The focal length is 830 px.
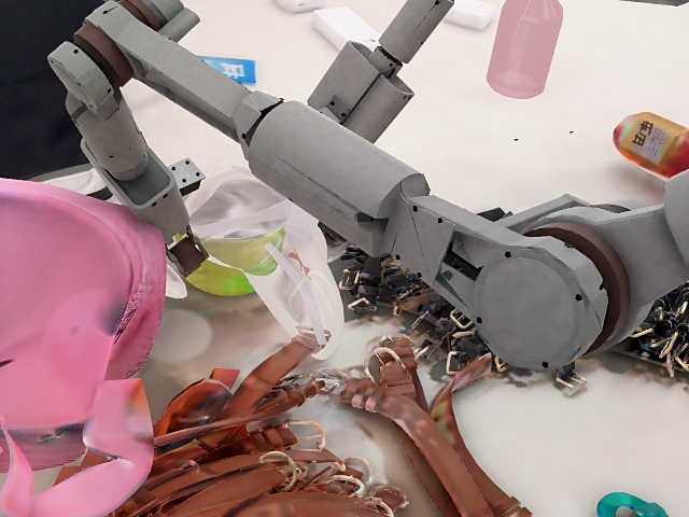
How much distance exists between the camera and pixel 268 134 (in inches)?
18.71

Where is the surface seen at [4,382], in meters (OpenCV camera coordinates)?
(-0.266, 0.097, 0.653)

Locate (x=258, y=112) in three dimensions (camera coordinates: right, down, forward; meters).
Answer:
(-0.050, -0.085, 0.486)

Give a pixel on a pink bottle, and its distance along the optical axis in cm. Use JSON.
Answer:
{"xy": [535, 29], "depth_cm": 125.4}

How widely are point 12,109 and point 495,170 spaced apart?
0.644 meters

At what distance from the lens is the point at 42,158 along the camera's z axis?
3.450ft

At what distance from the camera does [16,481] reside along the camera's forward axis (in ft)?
1.670

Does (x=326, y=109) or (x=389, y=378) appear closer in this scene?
(x=389, y=378)

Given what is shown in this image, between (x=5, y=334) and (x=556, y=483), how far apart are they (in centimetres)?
49.2

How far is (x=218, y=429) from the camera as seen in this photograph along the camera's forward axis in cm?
66.8

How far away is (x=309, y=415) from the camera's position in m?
0.788

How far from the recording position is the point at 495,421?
0.805 metres

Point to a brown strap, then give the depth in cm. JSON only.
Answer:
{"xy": [452, 466], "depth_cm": 70.9}

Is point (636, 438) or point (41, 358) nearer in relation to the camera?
point (41, 358)

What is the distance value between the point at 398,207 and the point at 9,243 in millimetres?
358

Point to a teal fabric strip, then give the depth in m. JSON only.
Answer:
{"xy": [614, 501], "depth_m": 0.720}

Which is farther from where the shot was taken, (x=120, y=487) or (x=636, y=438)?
(x=636, y=438)

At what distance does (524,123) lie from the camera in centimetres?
127.5

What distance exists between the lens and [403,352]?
0.829 m

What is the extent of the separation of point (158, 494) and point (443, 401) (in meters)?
0.294
